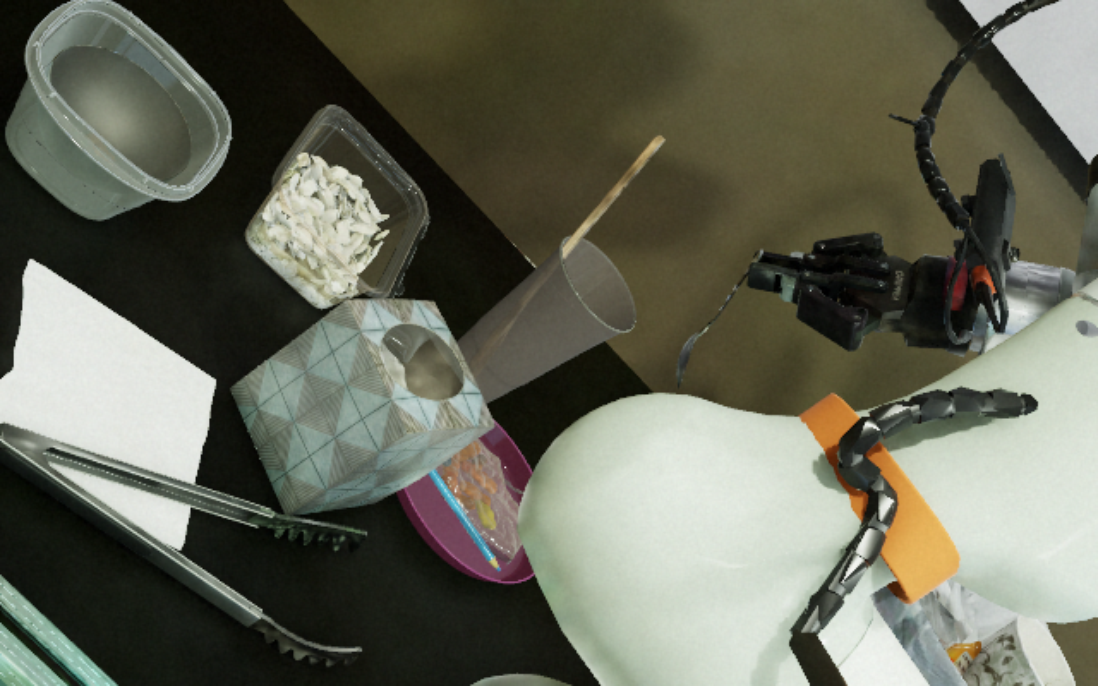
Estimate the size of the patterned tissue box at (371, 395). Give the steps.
Physical span ≈ 17.2 cm
Edge pixels: (257, 453), (460, 351)
Span in the image = sqrt((460 - 257)^2 + (453 - 351)^2) = 227 px
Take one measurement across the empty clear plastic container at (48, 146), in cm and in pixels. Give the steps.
Physical span ≈ 15.5 cm
Edge pixels: (29, 39), (188, 198)
Span in the image = sqrt((188 - 29)^2 + (198 - 39)^2) = 225 px
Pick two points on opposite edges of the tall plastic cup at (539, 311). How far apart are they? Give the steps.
Physical span ≈ 8.1 cm
Edge pixels: (523, 279), (565, 361)
Span in the image = sqrt((565 - 523)^2 + (361 - 279)^2) = 92 px
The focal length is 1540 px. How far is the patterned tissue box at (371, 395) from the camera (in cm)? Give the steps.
Distance from the camera = focal length * physical span / span in the image = 1540 * 17.2 / 227 = 116.7 cm
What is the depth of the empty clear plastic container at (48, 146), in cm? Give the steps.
Distance from the camera = focal length * physical span / span in the image = 1540 * 15.5 / 225 = 106.1 cm
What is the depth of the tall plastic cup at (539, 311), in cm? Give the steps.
Distance from the camera = focal length * physical span / span in the image = 1540 * 8.1 / 92 = 135.6 cm
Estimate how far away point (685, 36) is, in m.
1.501
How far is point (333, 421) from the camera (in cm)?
111.8
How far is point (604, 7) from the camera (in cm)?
150.1
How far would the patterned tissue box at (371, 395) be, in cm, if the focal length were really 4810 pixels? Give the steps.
Distance from the camera = focal length * physical span / span in the image = 4810 * 17.2 / 227 = 364.5 cm
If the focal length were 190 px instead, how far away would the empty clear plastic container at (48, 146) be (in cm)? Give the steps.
Distance from the camera = focal length * physical span / span in the image = 190 * 15.5 / 225 = 13.1 cm
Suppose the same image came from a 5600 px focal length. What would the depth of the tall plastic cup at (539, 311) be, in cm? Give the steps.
Distance from the camera = focal length * physical span / span in the image = 5600 * 8.1 / 92 = 493.0 cm
